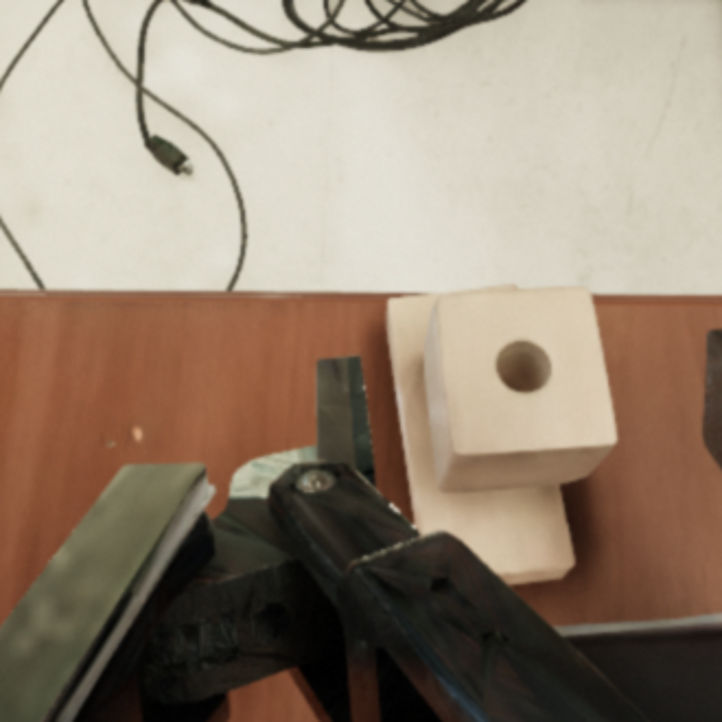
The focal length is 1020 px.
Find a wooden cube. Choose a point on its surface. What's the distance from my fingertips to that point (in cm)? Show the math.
Where the fingertips would meet: at (529, 386), depth ≈ 17.2 cm
Wooden cube: at (506, 427), depth ≈ 17.5 cm
Ahead = object depth − fingertip depth = 17.5 − 17.2 = 0.3 cm
Right of the fingertips ≈ -0.3 cm
Down from the fingertips ≈ 0.7 cm
Distance = √(ahead² + right² + down²) = √(0.3² + (-0.3)² + 0.7²) = 0.8 cm
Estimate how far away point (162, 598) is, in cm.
10.6
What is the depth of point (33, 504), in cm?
21.6
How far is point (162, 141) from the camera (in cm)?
112.7
